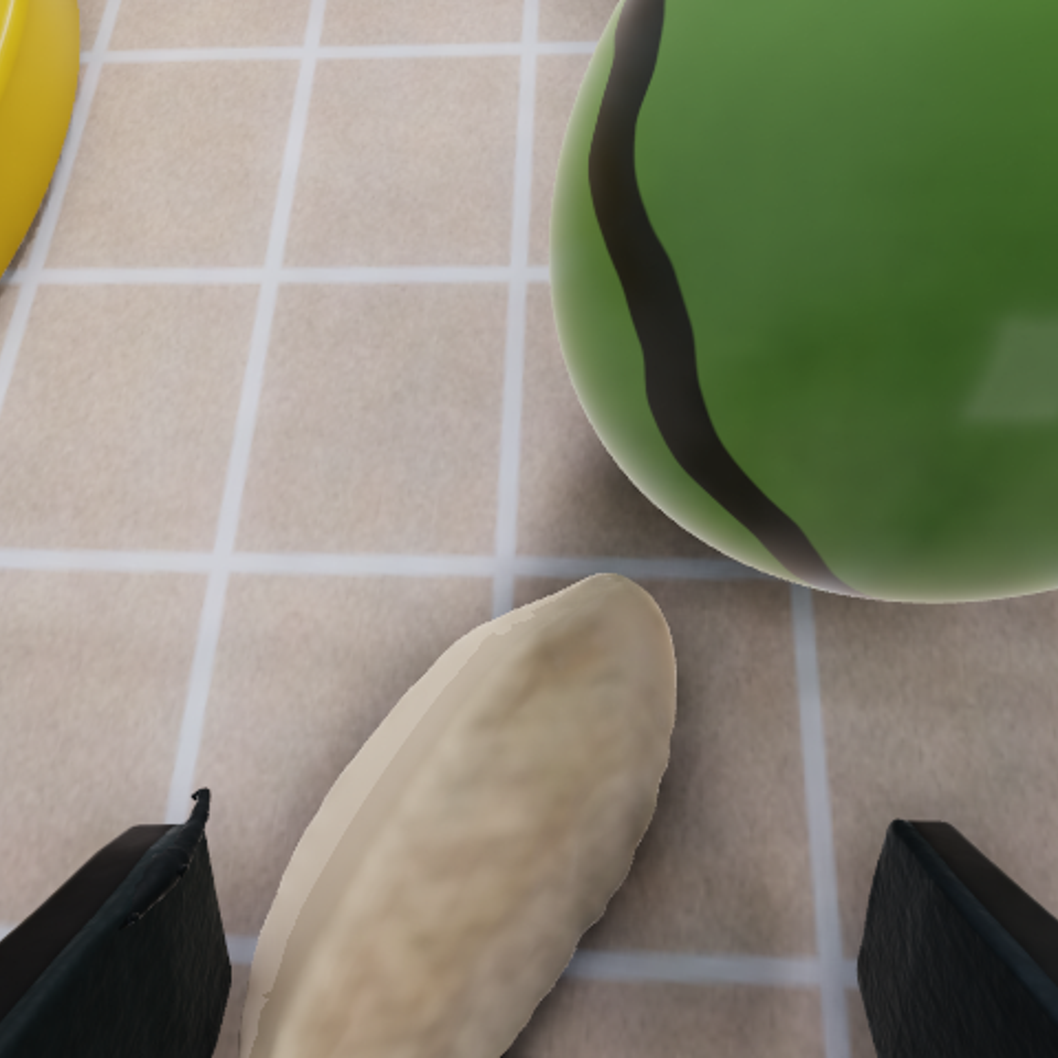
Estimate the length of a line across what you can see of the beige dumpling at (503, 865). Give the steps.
Physical size ≈ 3.2 cm
Endpoints: (350, 760), (591, 925)
Apparent size = √((591 − 350)² + (925 − 760)²) = 292 px
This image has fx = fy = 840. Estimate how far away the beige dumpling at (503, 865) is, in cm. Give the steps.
Distance = focal length × physical size ÷ apparent size = 840 × 3.2 ÷ 292 = 9.2 cm
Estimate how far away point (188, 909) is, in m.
0.073
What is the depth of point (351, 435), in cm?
12.1
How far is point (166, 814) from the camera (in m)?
0.103
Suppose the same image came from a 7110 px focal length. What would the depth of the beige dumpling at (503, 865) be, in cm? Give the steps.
Distance = focal length × physical size ÷ apparent size = 7110 × 3.2 ÷ 292 = 77.9 cm
